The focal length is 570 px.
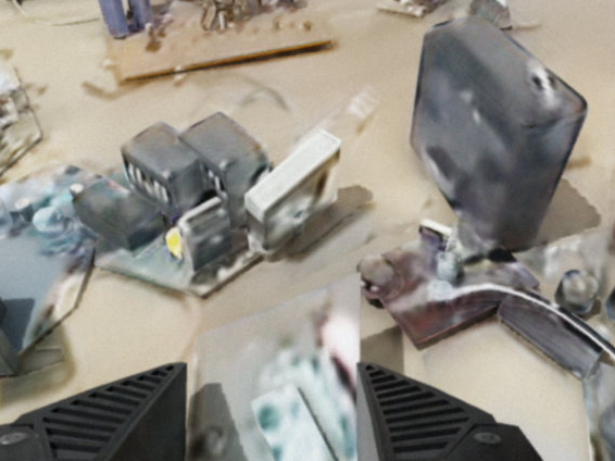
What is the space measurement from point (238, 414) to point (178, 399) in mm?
22

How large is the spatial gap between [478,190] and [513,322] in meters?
0.06

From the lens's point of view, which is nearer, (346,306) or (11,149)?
(346,306)

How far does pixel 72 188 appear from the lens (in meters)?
0.27

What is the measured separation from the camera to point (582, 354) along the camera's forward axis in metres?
0.21

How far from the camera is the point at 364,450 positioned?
137 millimetres

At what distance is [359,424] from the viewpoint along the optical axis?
15.2 cm

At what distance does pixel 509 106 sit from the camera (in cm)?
21.1

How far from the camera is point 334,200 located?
273mm

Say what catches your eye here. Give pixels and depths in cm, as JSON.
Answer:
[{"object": "brown board", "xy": [241, 27], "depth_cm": 38.4}, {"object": "black power adapter", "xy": [502, 113], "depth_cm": 21.2}, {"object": "dark red circuit board", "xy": [418, 281], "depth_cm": 24.0}]

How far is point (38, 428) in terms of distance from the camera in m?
0.12

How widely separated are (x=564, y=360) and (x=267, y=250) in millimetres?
125

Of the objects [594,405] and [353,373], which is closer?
[353,373]

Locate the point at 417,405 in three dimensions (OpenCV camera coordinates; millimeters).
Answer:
(24, 38, 129)

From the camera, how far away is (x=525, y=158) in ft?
0.70

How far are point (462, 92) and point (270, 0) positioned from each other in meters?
0.23

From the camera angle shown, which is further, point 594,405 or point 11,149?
point 11,149

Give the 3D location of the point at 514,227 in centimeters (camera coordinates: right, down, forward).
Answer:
(9.0, -0.2, 24.5)
